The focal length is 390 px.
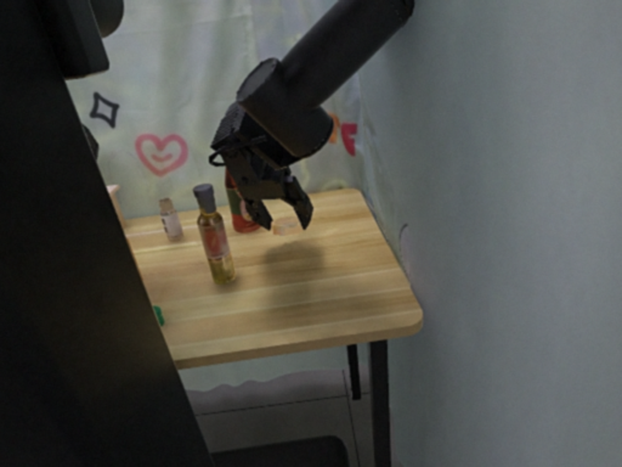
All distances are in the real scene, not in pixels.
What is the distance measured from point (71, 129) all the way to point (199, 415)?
49.61 inches

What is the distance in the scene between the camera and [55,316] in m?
0.28

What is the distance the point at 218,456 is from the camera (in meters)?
0.98

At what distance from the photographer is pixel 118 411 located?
0.34 metres

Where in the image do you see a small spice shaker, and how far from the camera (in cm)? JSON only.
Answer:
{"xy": [173, 229], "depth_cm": 87.2}

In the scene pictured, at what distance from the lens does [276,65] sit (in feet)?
1.55

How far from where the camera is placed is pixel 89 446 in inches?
11.94

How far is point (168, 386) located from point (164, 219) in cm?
48.1

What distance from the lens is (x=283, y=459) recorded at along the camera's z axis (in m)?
0.96

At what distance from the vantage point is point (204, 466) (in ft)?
1.78

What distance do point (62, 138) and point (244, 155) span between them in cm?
26.7

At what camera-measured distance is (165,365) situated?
458 millimetres

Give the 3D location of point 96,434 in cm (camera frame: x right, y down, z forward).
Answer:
(-17.0, 15.9, 30.8)

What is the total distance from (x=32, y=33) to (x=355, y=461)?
123.1 centimetres

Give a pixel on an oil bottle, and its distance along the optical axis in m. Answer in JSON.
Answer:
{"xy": [221, 258], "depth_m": 0.689}

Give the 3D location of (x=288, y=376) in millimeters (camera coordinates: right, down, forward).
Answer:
(-84, 533, 1454)

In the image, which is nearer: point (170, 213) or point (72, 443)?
point (72, 443)

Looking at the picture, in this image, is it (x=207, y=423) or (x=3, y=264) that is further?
(x=207, y=423)

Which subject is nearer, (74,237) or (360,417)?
(74,237)
